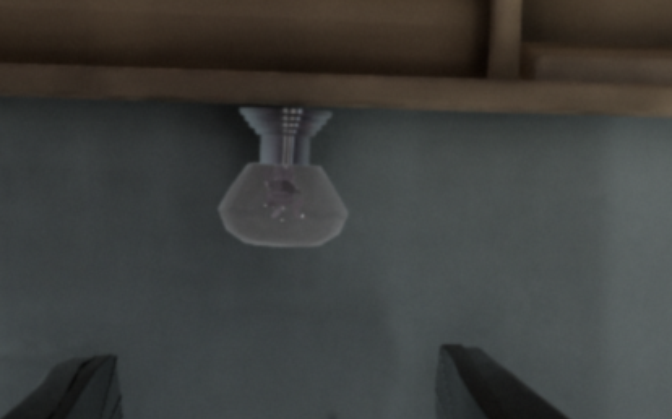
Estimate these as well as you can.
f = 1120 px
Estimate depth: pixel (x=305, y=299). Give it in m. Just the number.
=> 0.17
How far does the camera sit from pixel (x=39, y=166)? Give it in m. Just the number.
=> 0.17
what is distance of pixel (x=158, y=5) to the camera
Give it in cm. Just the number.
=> 16
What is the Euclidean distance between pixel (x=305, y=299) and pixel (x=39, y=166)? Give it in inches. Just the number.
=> 2
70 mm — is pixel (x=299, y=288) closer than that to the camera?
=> No
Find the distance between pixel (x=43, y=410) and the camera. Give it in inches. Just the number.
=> 5
